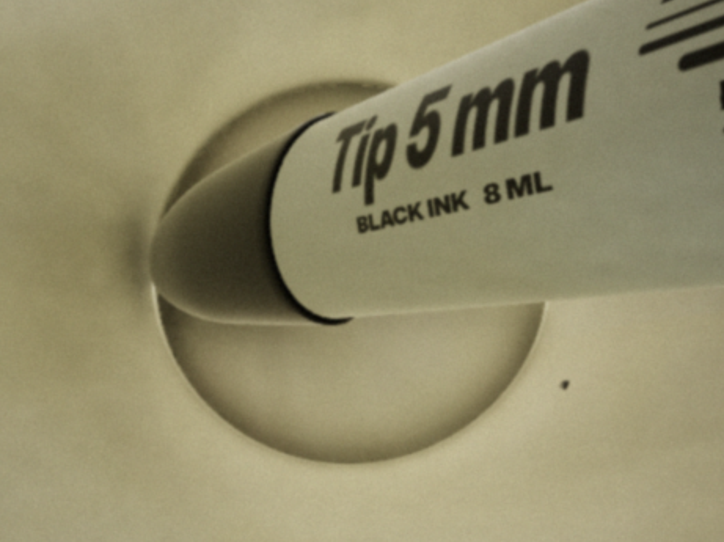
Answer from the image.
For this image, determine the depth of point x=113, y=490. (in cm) roughly 8cm
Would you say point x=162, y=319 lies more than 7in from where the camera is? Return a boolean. false
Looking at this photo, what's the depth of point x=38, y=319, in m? roughly 0.09m
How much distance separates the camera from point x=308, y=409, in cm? roughly 13cm
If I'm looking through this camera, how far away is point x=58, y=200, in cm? roughly 10cm
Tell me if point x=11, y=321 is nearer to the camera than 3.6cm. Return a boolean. false
